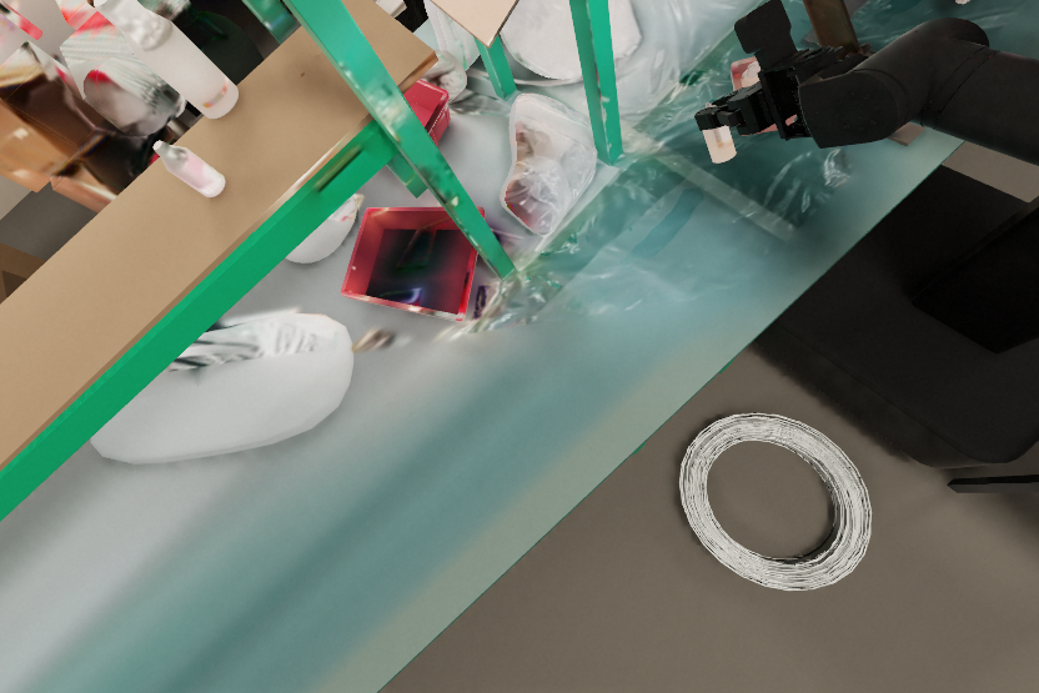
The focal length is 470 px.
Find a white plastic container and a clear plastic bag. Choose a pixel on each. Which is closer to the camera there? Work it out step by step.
White plastic container: pixel (191, 83), depth: about 67.2 cm
Clear plastic bag: pixel (551, 129), depth: about 100.5 cm
Comparison: 67.2 < 100.5
Closer: white plastic container
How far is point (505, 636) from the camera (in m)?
1.419
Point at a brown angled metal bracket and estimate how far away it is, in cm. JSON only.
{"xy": [828, 29], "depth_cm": 88.3}
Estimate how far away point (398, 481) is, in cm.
94.4
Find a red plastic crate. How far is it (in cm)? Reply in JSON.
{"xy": [431, 249], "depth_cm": 112.0}
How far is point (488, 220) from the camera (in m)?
1.098
